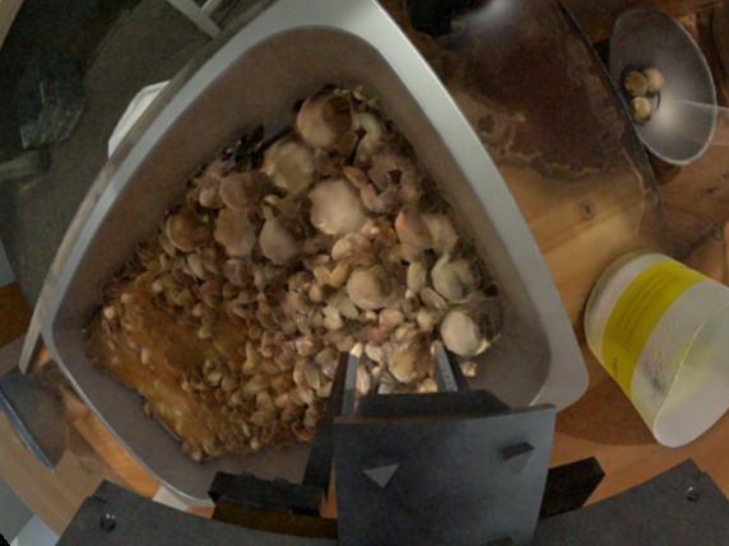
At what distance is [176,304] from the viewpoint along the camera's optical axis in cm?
31.6

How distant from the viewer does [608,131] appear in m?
0.238

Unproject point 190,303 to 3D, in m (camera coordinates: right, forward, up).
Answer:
(-0.185, 0.305, -0.034)

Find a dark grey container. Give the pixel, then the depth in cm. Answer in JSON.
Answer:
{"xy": [47, 110], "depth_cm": 88.1}

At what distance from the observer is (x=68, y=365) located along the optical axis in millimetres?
286

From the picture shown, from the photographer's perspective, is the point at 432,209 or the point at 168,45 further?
the point at 168,45

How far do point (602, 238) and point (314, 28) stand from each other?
330 mm

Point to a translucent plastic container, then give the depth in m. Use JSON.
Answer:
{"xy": [685, 349], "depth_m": 0.146}

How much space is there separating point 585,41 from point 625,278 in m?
0.249

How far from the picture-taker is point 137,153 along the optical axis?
0.557ft

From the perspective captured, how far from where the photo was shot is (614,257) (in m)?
0.279

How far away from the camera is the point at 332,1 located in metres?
0.127

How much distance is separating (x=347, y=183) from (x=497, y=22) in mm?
222

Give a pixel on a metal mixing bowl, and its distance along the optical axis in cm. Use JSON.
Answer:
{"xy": [42, 400], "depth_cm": 39.6}

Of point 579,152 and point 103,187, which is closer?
point 579,152

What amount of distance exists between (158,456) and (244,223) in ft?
1.195

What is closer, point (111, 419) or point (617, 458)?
point (617, 458)

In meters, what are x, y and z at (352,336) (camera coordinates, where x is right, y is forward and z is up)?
(-0.011, 0.279, -0.056)

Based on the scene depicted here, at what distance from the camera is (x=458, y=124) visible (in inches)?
5.58

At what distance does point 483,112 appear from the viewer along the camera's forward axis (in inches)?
10.13
